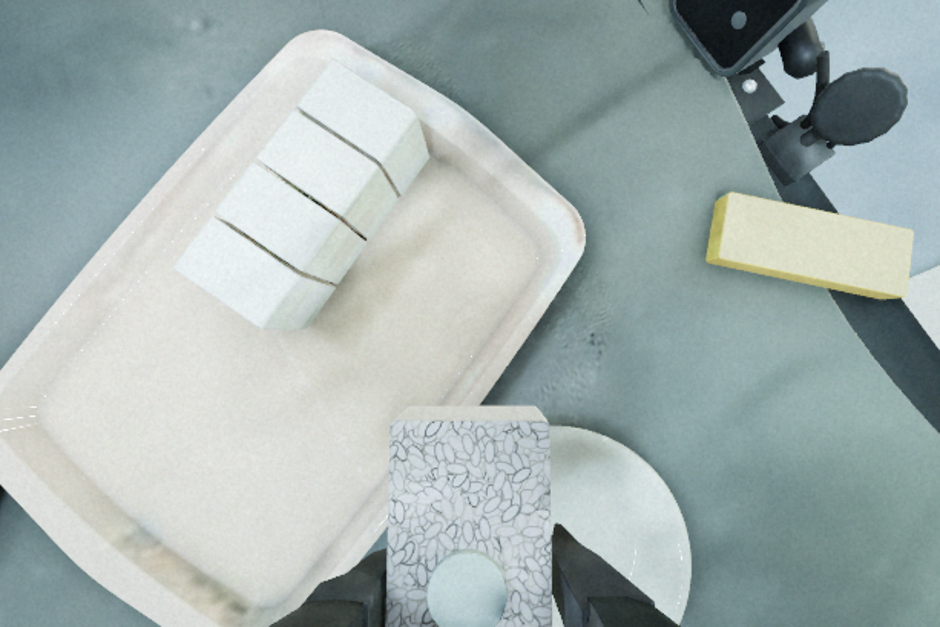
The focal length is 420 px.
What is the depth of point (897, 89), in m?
0.15
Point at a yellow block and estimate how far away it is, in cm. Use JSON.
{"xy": [802, 247], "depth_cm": 17.1}
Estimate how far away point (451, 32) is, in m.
0.19
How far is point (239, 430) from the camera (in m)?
0.17
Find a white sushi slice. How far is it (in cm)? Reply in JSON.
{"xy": [335, 98], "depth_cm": 14.4}
